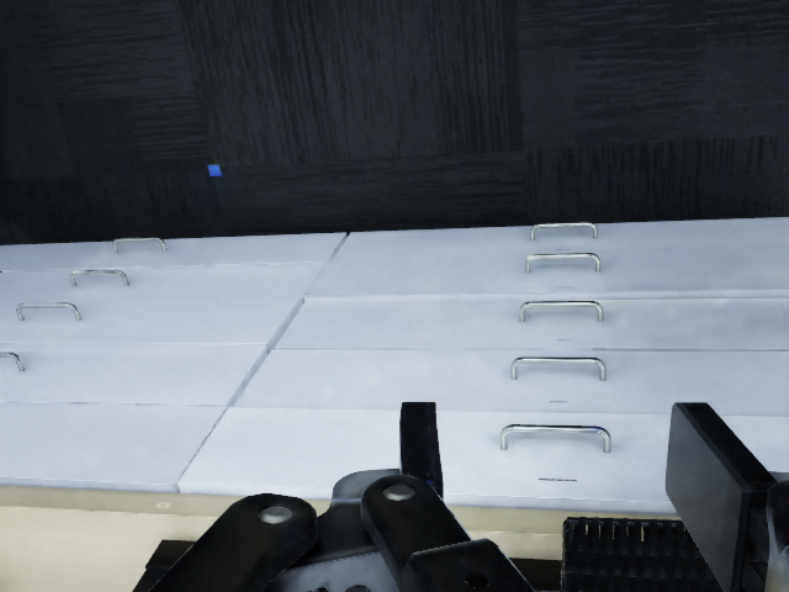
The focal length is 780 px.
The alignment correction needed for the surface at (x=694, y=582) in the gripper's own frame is 16.9 centimetres right and 25.9 centimetres down.
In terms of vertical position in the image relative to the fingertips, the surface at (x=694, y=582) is further down.
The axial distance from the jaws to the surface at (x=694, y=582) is 32.6 centimetres.
